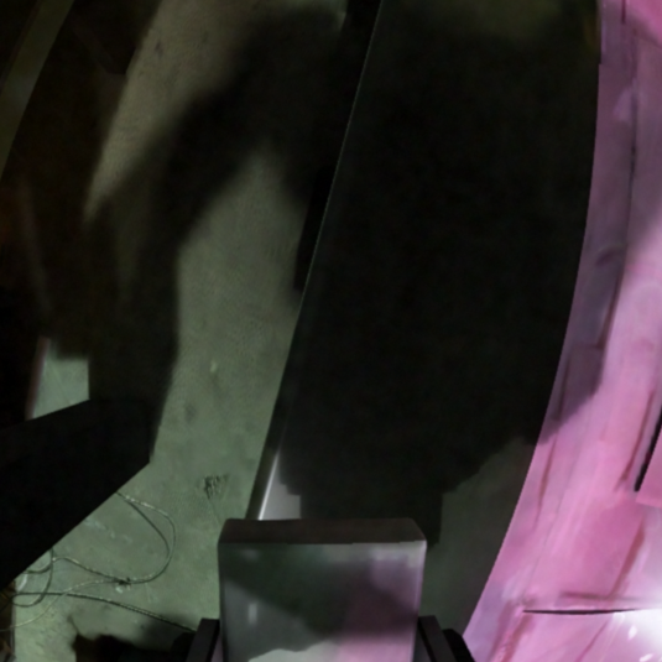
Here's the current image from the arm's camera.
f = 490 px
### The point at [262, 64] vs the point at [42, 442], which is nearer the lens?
The point at [42, 442].

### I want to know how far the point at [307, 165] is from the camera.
About 1001 mm.

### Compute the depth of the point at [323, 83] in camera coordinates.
About 998 mm.

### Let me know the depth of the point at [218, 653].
About 115 mm.

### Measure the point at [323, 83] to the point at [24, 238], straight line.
About 778 mm.

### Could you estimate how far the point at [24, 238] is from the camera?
About 977 mm.

